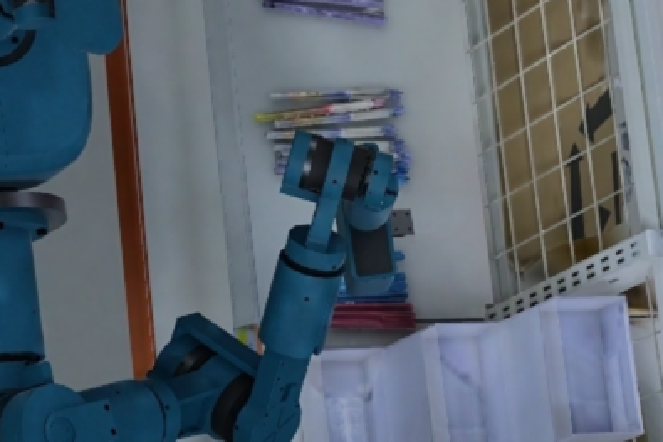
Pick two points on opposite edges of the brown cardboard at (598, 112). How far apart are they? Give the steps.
True size ≈ 5.8 cm
Edge pixels: (595, 89), (602, 141)
Size in the image = √((602 - 595)² + (141 - 89)²) = 52 px
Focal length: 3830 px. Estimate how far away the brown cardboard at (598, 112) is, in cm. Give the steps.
Depth = focal length × true size / size in the image = 3830 × 5.8 / 52 = 427.2 cm
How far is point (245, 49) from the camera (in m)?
4.273
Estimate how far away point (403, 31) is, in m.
4.373
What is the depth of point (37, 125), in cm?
358.3
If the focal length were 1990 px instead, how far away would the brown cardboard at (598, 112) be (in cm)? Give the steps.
Depth = focal length × true size / size in the image = 1990 × 5.8 / 52 = 222.0 cm
